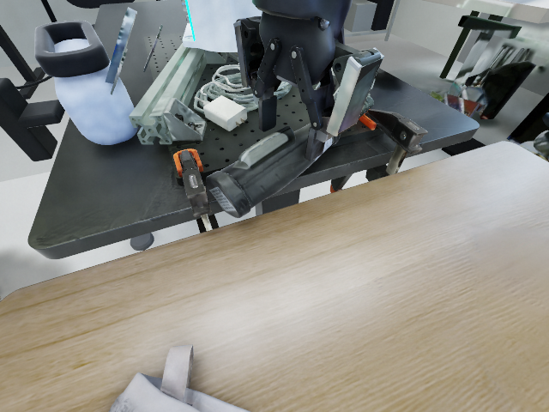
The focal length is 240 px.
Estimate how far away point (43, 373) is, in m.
0.17
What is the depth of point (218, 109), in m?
0.34
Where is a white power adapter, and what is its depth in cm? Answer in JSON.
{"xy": [222, 114], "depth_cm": 32.9}
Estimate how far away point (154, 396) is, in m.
0.14
